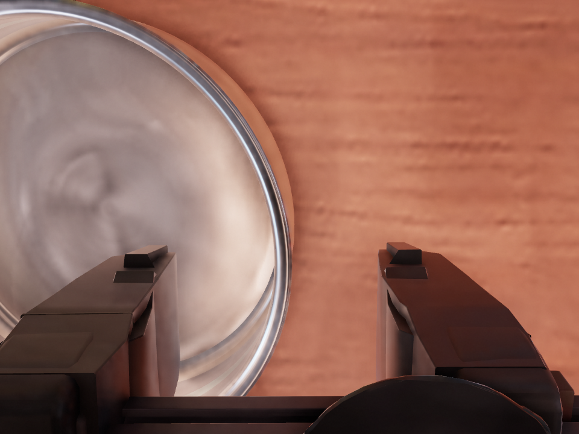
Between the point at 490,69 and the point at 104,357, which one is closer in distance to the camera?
the point at 104,357

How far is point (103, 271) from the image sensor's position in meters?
0.12

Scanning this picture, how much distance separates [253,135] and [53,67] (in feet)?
0.19

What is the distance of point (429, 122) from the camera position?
15.7 cm

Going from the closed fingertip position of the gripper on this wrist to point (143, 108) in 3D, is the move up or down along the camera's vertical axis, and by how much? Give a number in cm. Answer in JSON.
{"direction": "up", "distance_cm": 4.1}

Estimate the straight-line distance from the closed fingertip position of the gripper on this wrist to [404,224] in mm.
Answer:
42

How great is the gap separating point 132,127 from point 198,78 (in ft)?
0.13

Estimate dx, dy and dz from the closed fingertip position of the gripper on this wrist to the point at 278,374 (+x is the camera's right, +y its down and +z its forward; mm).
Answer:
(0, 21, 46)

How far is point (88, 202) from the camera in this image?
0.585 ft

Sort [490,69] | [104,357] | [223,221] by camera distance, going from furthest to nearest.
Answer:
[223,221], [490,69], [104,357]

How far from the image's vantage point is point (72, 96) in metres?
0.17

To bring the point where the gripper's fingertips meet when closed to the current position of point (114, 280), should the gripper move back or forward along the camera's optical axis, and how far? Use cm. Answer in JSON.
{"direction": "back", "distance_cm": 2.0}

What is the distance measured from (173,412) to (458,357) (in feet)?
0.12

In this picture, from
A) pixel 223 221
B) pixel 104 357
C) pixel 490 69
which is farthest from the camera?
pixel 223 221

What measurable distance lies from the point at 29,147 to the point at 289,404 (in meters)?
0.11

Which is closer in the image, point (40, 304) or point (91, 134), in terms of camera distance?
point (40, 304)

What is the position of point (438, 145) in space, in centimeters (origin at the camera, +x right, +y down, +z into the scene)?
(3.1, -1.5, 15.8)

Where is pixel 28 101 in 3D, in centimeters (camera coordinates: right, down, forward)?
(-5.9, -2.6, 17.3)

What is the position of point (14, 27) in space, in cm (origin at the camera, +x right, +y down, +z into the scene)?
(-5.7, -3.9, 15.9)

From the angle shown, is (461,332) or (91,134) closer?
(461,332)

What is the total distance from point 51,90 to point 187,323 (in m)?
0.06

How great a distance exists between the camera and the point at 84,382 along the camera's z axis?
0.09 meters

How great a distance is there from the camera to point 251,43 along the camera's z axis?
0.16 metres

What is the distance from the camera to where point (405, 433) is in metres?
0.08

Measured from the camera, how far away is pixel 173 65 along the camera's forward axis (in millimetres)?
137

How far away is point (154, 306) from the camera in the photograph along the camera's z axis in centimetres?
11.5

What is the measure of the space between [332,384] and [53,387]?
10.3 centimetres
